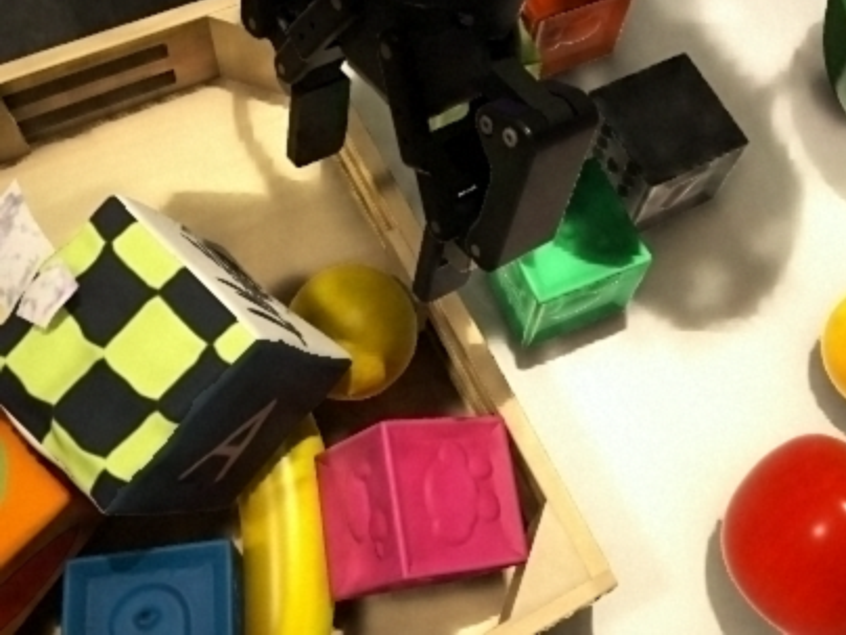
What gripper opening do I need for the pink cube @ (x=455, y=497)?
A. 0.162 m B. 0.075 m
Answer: B. 0.075 m
